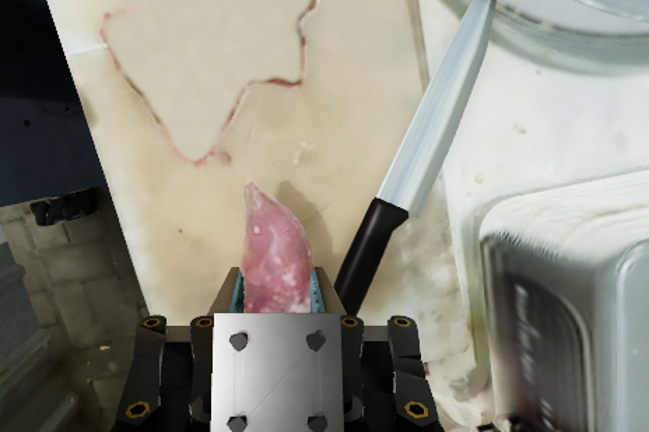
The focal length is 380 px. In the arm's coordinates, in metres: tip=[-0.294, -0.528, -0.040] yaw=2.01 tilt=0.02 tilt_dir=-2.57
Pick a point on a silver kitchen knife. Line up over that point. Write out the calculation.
Silver kitchen knife: at (459, 70)
Spot straight below the gripper: (277, 284)
Gap right in the image: about 0.115 m
Gap up in the image: about 0.124 m
Image right, in the arm's axes = (cos(yaw), sin(yaw)) = (cos(2.01), sin(2.01)) = (-0.425, 0.905)
Image up, in the arm's axes = (-sin(yaw), cos(yaw)) = (-0.905, -0.425)
Move = gap right * image right + gap up * image up = 0.115 * (-0.425, 0.905) + 0.124 * (-0.905, -0.425) = (-0.161, 0.051) m
Goal = tip + move = (-0.294, -0.528) + (-0.161, 0.051) = (-0.455, -0.477) m
Distance to move = sqrt((-0.161)^2 + 0.051^2) = 0.169 m
Lined up before the move (within 0.02 m)? 0.169 >= 0.02, so no
